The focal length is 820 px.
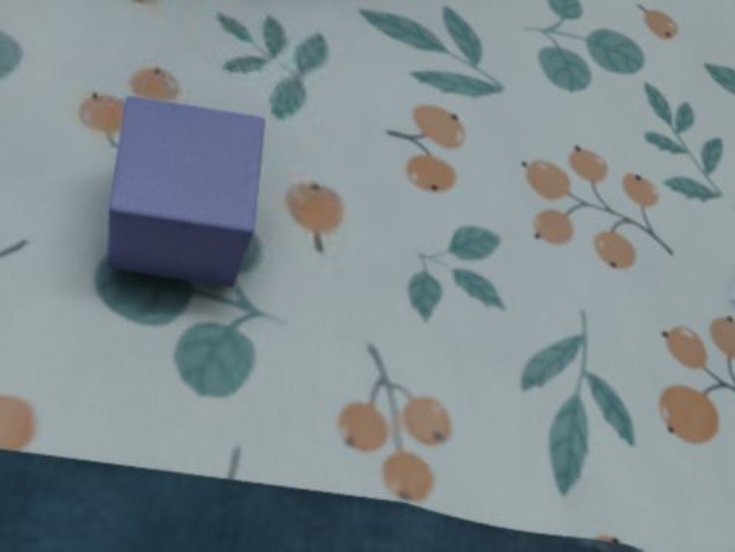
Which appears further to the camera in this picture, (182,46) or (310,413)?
(182,46)

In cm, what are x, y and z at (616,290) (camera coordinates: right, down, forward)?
(12.2, 0.7, 40.3)

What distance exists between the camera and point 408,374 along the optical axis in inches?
13.88

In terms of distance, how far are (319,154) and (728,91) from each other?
10.29 inches

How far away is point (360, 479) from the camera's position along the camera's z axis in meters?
0.328

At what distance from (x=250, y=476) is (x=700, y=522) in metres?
0.200

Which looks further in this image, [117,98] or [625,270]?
[625,270]

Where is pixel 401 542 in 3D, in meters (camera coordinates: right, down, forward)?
(0.014, 0.104, 0.323)

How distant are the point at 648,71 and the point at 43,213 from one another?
337 mm

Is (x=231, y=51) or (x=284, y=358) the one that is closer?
(x=284, y=358)

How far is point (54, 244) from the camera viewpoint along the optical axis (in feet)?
1.089

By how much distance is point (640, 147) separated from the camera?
0.447 metres

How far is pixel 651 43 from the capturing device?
1.591 ft

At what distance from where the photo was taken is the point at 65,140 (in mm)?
352

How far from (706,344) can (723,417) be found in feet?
0.121

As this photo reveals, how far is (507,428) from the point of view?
355 mm

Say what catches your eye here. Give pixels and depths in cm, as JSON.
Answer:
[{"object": "purple cube", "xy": [202, 164], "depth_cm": 30.7}]

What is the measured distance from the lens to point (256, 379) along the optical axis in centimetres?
33.3
